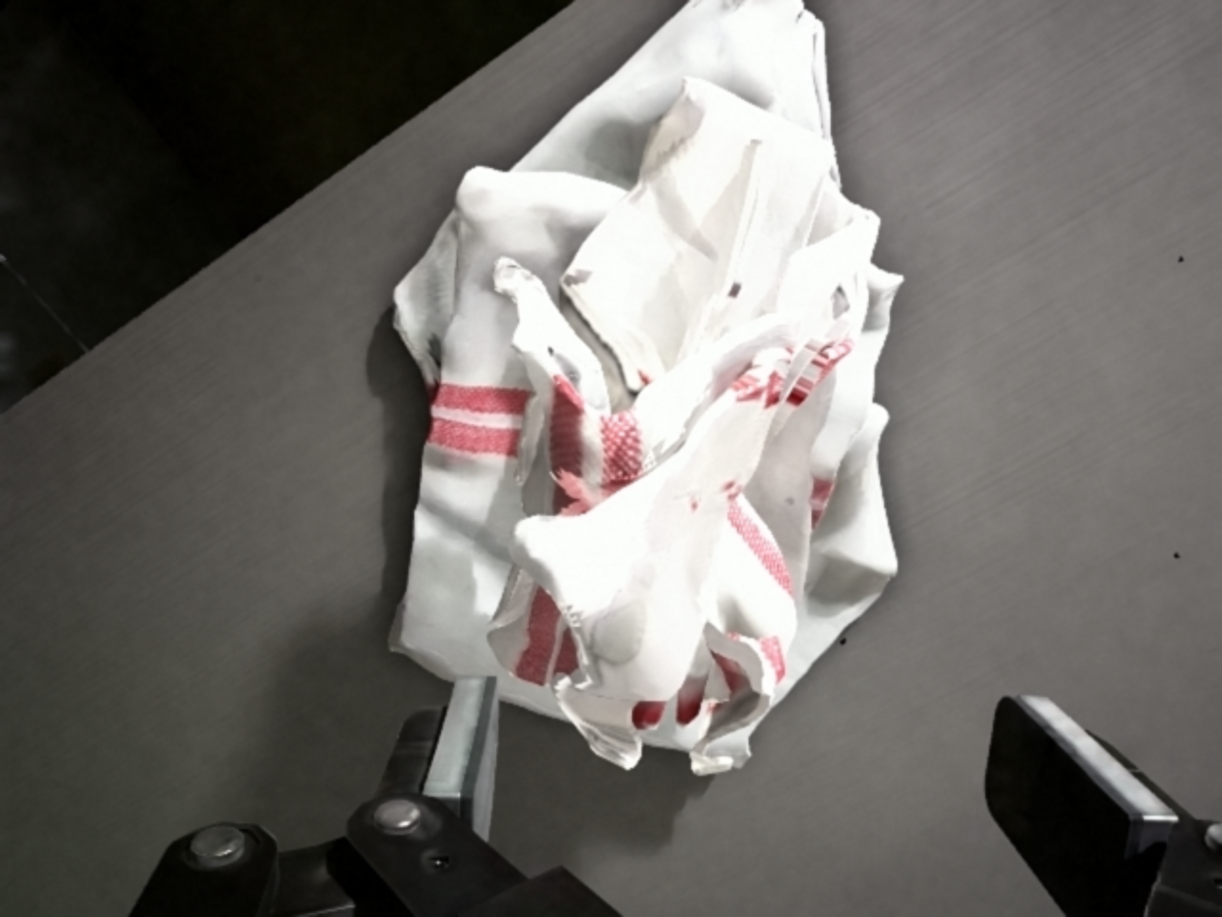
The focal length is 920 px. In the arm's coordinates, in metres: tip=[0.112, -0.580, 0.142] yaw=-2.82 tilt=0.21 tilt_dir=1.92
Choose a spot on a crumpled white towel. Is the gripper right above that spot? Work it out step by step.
Crumpled white towel: at (610, 457)
Where the gripper would land: (690, 511)
Gap right in the picture ≈ -0.022 m
Gap up in the picture ≈ 0.018 m
Picture right, in the arm's axes = (cos(yaw), sin(yaw)) = (cos(-2.82), sin(-2.82)) = (-0.949, -0.316)
Picture up, in the arm's axes = (-sin(yaw), cos(yaw)) = (0.316, -0.949)
Move = gap right × picture right + gap up × picture up = -0.022 × (-0.949, -0.316) + 0.018 × (0.316, -0.949) = (0.027, -0.010) m
New position = tip + move = (0.112, -0.580) + (0.027, -0.010) = (0.139, -0.590) m
Length of the move = √(0.027² + (-0.010)²) = 0.029 m
Lined up (within 0.02 m)? 0.029 ≥ 0.02, so no
